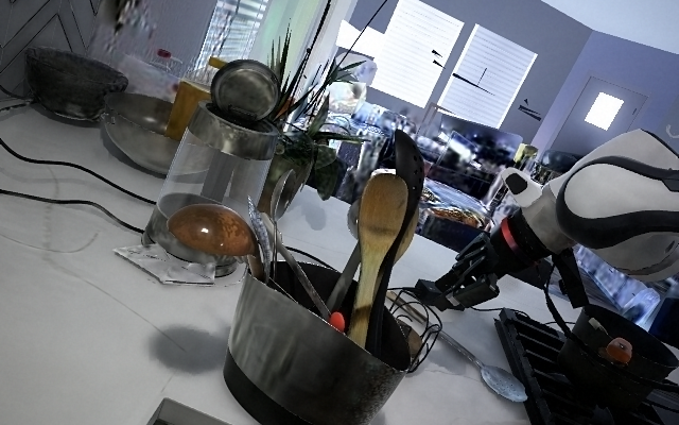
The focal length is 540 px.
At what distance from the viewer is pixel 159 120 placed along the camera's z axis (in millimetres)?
1255

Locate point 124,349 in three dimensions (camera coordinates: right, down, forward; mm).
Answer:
(-246, 156, 623)

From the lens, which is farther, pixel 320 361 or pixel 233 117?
pixel 233 117

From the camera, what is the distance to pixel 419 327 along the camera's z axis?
3.196 ft

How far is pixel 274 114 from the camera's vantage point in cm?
111.4

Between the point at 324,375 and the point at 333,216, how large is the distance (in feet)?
2.605

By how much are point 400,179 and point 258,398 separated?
11.23 inches

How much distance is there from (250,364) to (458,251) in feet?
3.805

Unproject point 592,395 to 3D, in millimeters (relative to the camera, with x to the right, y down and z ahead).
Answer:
(426, 308, 915)

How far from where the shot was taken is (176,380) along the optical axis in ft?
2.003

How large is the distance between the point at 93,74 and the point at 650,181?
1.149m

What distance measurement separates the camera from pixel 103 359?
594mm

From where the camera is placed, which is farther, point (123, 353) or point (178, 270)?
point (178, 270)

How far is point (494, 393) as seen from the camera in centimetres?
87.2

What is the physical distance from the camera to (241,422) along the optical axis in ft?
1.948

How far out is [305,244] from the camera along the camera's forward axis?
1.100 m

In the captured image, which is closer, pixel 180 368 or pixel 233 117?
pixel 180 368
